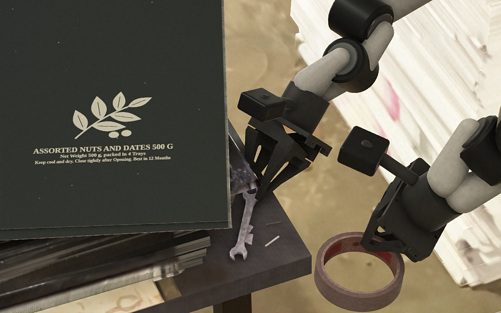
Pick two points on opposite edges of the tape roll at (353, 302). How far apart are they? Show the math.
True size ≈ 9.7 cm
Edges: (318, 250), (397, 296)
Size in pixels = √((397 - 318)² + (296 - 250)²) = 91 px
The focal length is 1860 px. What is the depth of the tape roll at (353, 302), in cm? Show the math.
Depth = focal length · true size / size in pixels = 1860 · 9.7 / 91 = 198.3 cm
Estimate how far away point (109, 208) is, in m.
2.138
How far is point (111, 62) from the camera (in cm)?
232.7
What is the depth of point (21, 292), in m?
2.144
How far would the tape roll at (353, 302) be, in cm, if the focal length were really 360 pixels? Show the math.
Depth = focal length · true size / size in pixels = 360 · 9.7 / 91 = 38.4 cm
